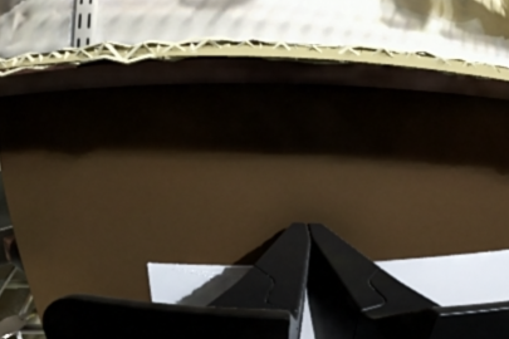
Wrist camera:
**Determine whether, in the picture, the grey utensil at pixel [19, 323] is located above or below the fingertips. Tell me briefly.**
The grey utensil at pixel [19, 323] appears below the fingertips in the picture.

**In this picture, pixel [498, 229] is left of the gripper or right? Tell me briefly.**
Relative to the gripper, pixel [498, 229] is on the right.

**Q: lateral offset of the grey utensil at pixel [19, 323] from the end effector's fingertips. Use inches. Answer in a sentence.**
The side offset from the fingertips to the grey utensil at pixel [19, 323] works out to 5.6 in to the left.

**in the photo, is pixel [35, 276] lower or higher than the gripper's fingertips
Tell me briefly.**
Pixel [35, 276] is lower in the photo.

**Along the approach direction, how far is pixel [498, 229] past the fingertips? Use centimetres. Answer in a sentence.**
The forward offset of pixel [498, 229] from the gripper's fingertips along the gripper's pointing direction is 0.6 cm.

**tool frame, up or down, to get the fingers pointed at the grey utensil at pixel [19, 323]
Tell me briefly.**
The gripper should go down.

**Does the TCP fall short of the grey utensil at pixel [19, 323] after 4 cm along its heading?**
no

